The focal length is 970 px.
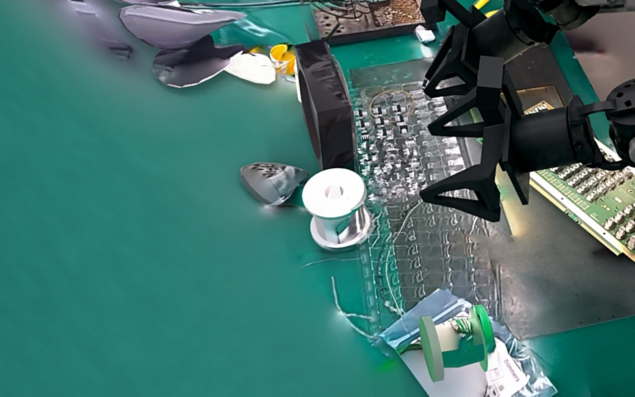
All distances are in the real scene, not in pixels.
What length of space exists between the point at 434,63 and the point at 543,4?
18.5 centimetres

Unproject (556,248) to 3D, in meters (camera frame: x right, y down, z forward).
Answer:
(0.264, 0.055, 1.071)

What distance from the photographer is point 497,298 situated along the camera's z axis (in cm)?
102.7

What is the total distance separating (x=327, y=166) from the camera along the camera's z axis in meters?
1.140

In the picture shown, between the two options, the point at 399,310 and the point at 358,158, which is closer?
the point at 399,310

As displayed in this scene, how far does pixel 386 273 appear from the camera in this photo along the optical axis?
41.72 inches

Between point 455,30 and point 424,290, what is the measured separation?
34.4cm

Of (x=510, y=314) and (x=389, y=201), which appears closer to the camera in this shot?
(x=510, y=314)

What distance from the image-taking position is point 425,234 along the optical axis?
109.2 centimetres

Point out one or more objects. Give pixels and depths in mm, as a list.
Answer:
- black cooling fan [328,98]: 1085 mm
- green wire spool [455,349]: 938 mm

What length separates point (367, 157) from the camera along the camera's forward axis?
3.823 ft

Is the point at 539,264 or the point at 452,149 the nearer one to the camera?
the point at 539,264

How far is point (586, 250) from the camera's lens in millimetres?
1066

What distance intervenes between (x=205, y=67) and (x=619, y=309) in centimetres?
61.1

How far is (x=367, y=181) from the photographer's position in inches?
44.99

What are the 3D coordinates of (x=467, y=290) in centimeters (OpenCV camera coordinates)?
(16.1, 9.9, 104.0)

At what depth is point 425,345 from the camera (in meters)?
0.960

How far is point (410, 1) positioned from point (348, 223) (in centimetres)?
43.4
